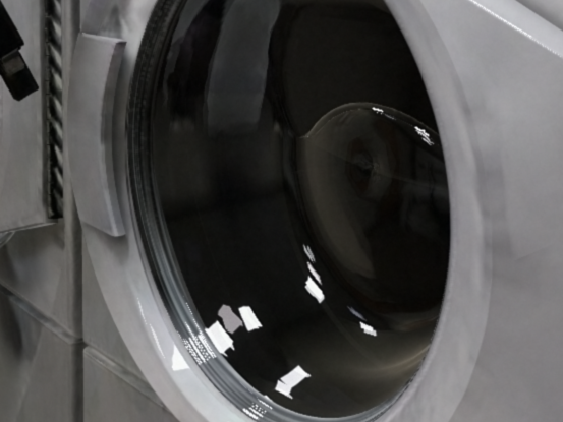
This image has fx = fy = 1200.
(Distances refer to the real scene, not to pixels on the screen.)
how far between the spot at (110, 234) and the spot at (232, 373) -> 16.9 centimeters
Find the depth of the spot at (232, 373). -> 102.9 centimeters
Of the spot at (437, 385) and the spot at (130, 148), which is a longer way from the camera? -> the spot at (130, 148)
Does the spot at (152, 315) sit beyond the 200 centimeters mark from the camera? (Y/N) -> N
In this picture, how far from the camera is the spot at (110, 234)? -> 107.5 centimeters
